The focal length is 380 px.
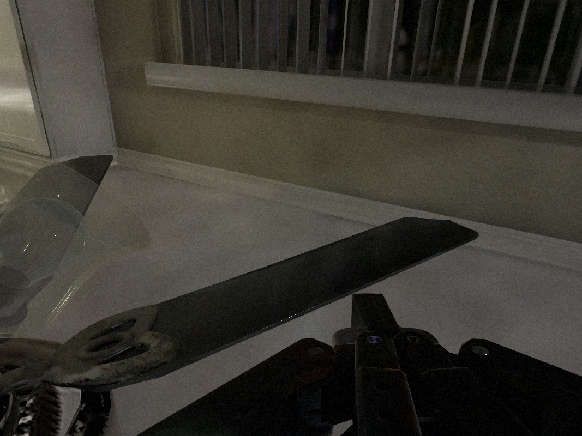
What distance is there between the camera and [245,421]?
86 mm

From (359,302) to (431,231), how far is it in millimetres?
465

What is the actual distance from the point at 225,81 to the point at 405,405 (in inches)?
56.47

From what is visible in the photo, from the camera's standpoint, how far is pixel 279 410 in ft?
0.313

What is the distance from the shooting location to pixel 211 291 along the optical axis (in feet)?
1.519

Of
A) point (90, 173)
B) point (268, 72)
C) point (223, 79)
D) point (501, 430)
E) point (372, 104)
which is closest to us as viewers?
point (501, 430)

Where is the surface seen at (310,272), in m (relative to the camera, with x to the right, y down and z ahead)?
(0.025, 0.068, 0.482)

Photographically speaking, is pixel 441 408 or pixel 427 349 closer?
pixel 441 408

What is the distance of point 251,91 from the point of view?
134.9 centimetres

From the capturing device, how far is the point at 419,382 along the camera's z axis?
0.097 metres

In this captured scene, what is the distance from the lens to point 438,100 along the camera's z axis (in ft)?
3.481

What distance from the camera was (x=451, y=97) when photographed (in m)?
1.043

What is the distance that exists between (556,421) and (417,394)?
3.5 cm

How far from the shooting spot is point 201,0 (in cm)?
147.2

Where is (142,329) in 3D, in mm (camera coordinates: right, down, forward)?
(-145, 109, 384)

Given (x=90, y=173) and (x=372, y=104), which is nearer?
(x=90, y=173)

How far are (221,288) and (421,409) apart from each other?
0.393 metres
